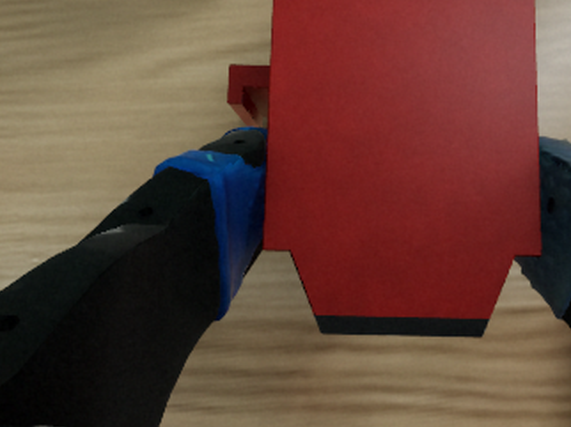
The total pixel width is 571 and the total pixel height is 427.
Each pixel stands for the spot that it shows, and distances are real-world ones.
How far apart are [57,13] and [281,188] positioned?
13.8cm

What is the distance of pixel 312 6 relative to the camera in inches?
3.96

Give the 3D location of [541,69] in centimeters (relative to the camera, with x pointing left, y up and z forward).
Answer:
(-8.4, 4.7, 18.6)

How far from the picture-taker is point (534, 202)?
9.7 centimetres

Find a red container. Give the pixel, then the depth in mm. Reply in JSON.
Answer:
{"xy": [417, 105], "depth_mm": 99}

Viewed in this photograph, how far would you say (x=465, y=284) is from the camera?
98 mm

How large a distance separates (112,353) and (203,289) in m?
0.03

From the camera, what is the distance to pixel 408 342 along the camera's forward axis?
7.35 inches

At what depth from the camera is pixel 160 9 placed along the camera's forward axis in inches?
7.72

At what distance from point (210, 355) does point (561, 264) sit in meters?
0.12

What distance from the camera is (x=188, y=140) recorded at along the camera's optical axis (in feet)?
0.64

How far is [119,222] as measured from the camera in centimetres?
8.4

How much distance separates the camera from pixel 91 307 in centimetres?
6.6

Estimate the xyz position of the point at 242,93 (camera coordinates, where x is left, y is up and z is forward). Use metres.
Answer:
(0.010, 0.029, 0.138)

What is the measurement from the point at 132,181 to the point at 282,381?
3.03 inches
